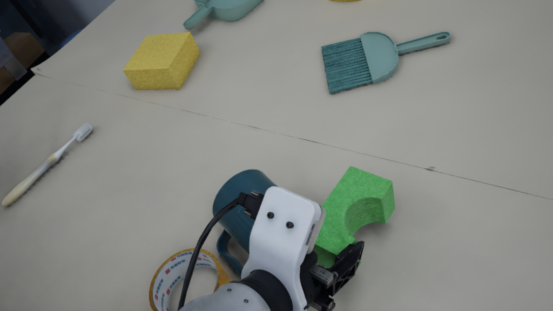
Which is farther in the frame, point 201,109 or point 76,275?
point 201,109

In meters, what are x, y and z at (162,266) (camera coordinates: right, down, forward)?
(-0.131, 0.129, 0.530)

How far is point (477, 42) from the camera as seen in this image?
0.680 metres

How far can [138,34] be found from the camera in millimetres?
992

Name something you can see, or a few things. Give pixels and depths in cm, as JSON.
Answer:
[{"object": "small teal brush", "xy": [340, 62], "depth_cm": 73.0}, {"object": "yellow block", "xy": [155, 58], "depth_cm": 81.3}, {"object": "toothbrush", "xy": [52, 158], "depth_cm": 76.9}]

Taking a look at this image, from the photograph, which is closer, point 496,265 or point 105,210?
point 496,265

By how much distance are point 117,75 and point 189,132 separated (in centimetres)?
27.6

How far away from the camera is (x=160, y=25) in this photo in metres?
0.991

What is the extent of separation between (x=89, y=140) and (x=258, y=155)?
0.329 metres

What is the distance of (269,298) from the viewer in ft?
1.175

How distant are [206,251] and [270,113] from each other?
0.264m

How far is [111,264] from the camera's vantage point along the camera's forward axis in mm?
606

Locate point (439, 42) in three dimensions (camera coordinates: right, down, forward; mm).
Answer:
(246, -170, 692)

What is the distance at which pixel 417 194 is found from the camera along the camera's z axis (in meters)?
0.544

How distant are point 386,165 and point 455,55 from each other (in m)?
0.222

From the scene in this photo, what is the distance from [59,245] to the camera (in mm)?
655

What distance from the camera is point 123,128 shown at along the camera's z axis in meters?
0.791

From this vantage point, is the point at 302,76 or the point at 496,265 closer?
the point at 496,265
